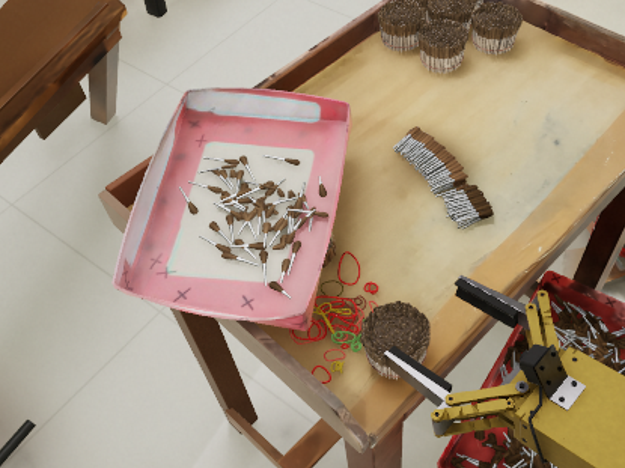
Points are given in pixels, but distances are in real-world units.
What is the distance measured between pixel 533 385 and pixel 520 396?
1.4 centimetres

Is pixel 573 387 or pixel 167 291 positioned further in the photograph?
pixel 167 291

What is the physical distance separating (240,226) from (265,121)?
0.180 metres

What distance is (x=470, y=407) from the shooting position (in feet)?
1.750

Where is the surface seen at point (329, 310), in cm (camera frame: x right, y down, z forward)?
(1.9, 8.8, 75.7)

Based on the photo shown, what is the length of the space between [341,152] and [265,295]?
0.744ft

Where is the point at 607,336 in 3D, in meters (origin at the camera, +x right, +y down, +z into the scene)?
(0.410, 0.142, 0.901)

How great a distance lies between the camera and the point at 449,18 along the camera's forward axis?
3.329ft

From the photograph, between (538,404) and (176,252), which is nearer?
(538,404)

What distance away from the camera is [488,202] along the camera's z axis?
831 mm

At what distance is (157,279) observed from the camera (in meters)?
0.755

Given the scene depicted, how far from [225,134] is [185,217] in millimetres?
143

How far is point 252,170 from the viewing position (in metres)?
0.844

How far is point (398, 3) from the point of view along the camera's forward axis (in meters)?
1.044

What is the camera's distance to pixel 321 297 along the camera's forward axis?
77.4cm

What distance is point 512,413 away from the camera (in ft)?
1.728

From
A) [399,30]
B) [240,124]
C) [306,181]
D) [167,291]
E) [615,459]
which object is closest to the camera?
[615,459]
